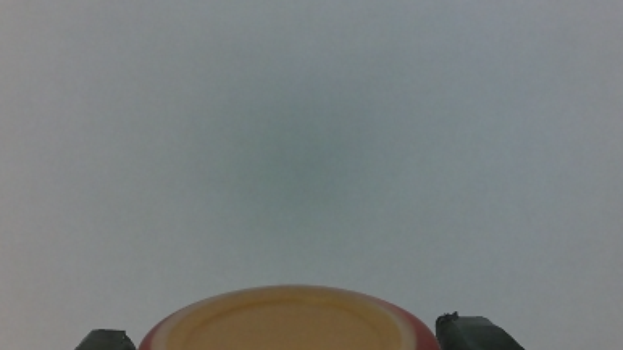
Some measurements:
1. Distance of the spot at pixel column 209, row 25 from the lens?
That's 26.1 cm.
2. From the camera, how far is the spot at pixel column 25, row 181?
That's 24.9 cm.
3. Is it the spot at pixel column 66, row 170 or the spot at pixel column 596, row 141 that's closer to the camera?
The closer one is the spot at pixel column 66, row 170.
4. Need depth of the spot at pixel column 397, row 208 from the camera.
Close to 30.6 cm.
5. Quick check: how far is the spot at pixel column 397, row 208 from the spot at pixel column 596, row 141?
About 7.5 cm apart.
6. How far is the spot at pixel column 236, row 8 to the spot at pixel column 209, row 25?
About 0.8 cm apart.
7. depth of the spot at pixel column 110, row 312
27.0 cm.
